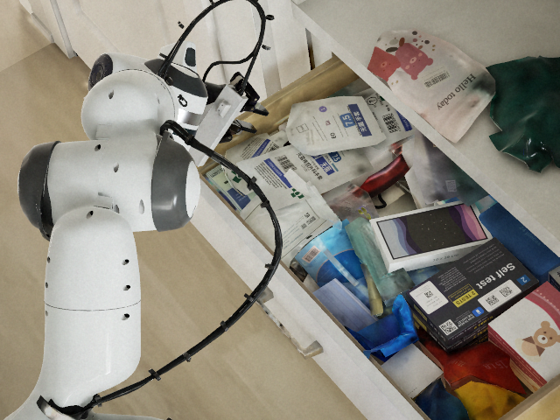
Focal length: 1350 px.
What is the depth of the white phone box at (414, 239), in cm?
224.2
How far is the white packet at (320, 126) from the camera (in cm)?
236.6
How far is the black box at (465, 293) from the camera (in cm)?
215.8
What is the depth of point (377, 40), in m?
2.186
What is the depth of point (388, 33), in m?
2.191
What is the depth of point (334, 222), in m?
2.195
